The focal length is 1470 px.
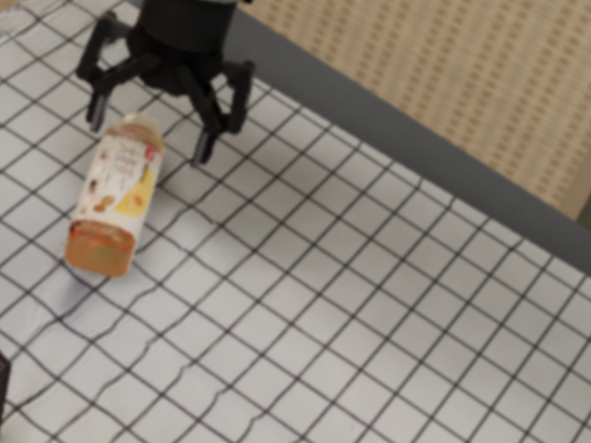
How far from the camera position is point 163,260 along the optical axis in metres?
1.34

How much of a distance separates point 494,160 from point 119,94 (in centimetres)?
67.7

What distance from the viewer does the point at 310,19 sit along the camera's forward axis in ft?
6.49

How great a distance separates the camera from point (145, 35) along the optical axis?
3.987 feet

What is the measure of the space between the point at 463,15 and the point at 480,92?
11.5 cm

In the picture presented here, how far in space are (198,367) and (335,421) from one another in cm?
12.7

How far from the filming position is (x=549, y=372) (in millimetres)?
1365

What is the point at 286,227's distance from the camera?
140.8 cm

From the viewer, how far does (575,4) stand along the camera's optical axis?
178.7 centimetres

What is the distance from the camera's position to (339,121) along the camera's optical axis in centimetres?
153.3

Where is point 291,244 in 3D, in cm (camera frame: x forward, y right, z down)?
(139.6, -0.3, 2.2)

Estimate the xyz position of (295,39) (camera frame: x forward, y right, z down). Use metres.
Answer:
(2.010, 0.000, -0.250)

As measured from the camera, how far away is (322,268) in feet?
4.54

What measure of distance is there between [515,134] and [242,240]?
670 mm
